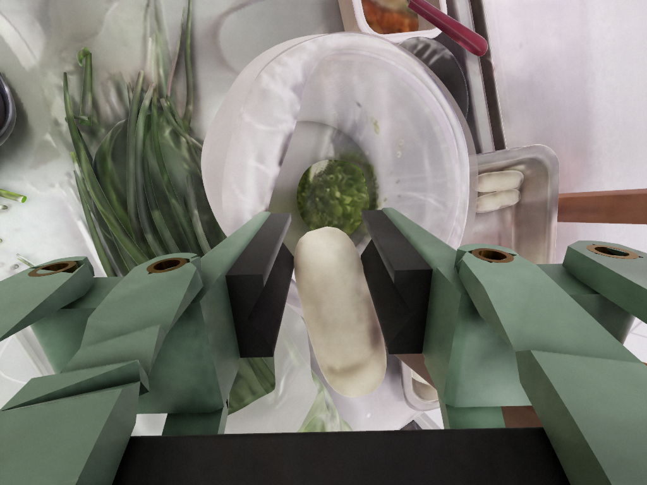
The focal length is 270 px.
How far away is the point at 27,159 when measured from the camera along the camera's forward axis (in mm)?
213

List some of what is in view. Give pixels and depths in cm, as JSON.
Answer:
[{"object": "spoon", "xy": [423, 7], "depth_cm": 26.6}]

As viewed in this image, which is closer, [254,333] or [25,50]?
[254,333]

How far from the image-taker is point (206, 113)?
10.04 inches

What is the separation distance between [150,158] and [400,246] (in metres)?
0.226

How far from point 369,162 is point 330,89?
97mm

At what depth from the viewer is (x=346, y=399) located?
1.133ft

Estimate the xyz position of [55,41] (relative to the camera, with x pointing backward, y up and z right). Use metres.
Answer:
(-0.212, 0.161, -0.214)

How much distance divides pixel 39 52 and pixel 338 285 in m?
0.306

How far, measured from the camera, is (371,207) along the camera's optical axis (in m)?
0.277

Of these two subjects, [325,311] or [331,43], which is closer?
[325,311]

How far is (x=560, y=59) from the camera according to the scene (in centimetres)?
35.5

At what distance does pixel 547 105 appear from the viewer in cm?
35.5

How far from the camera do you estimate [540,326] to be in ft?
0.095

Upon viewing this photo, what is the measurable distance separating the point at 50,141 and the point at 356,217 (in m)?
0.262

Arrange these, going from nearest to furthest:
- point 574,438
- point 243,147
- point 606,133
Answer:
point 574,438 → point 243,147 → point 606,133

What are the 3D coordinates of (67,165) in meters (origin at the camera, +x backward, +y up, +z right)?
(-0.222, 0.065, -0.214)

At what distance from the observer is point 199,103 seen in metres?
0.252
